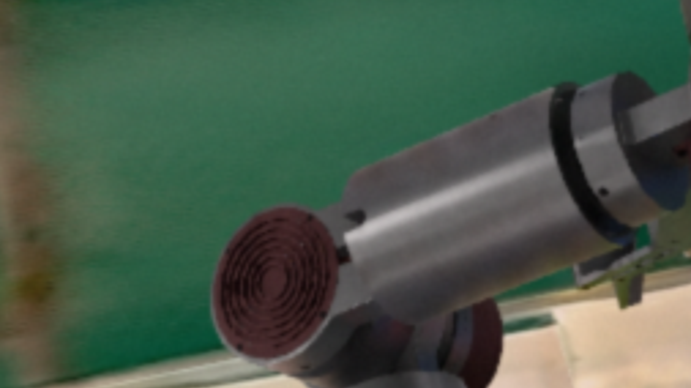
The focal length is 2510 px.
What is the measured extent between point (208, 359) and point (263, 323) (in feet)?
1.70

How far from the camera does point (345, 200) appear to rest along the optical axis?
1.07 meters

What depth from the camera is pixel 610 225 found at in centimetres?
103.5

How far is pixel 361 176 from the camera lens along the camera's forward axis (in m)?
1.07

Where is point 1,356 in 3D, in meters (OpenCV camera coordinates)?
(-0.225, 0.106, 1.641)

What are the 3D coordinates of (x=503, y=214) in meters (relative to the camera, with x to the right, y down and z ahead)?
(0.065, 0.008, 1.023)

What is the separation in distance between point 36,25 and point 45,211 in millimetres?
153

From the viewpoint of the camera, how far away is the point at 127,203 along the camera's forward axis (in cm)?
168.9

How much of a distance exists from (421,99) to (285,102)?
0.307 feet

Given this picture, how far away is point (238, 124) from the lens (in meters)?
1.71

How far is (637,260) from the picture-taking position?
123.9cm

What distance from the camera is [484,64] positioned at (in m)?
1.71

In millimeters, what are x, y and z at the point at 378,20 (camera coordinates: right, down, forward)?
(23, -120, 1741)

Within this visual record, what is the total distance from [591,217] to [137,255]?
68.9 cm

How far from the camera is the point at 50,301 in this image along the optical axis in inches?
65.26

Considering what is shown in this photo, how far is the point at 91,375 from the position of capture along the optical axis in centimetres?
162.6
